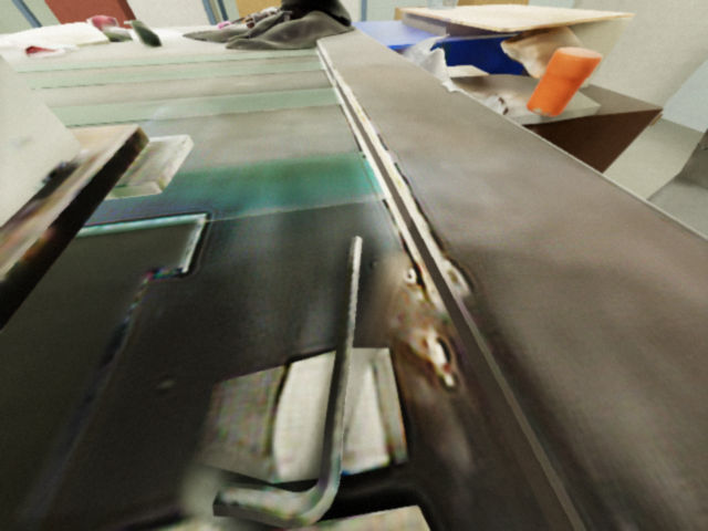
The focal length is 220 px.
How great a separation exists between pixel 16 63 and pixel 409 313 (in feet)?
2.444

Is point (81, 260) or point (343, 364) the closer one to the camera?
point (343, 364)

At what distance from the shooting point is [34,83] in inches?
11.00

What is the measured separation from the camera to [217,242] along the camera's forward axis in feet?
0.330

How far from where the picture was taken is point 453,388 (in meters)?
0.063

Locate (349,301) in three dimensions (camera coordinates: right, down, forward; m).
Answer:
(-0.002, 0.012, 0.073)

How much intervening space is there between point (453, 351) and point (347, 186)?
0.326ft

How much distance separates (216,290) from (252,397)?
0.044 metres

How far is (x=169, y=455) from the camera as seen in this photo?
5.5 cm

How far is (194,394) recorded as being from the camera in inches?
2.49

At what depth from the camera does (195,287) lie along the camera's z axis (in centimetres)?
8.6

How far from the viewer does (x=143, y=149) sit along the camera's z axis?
7.5 centimetres

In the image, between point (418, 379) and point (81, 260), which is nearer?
point (418, 379)

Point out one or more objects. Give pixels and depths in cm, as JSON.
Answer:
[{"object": "black bag", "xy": [312, 22], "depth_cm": 41.1}, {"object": "hex key", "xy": [273, 512], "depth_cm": 4.4}, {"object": "black pouch", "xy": [142, 32], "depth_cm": 42.3}, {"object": "orange container", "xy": [566, 73], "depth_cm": 31.4}]

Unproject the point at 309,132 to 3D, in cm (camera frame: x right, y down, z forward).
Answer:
(-3.6, -10.8, 17.5)

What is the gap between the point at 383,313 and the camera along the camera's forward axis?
0.078 meters

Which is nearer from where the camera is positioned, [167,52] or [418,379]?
[418,379]

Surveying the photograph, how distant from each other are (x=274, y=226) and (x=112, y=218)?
86 mm
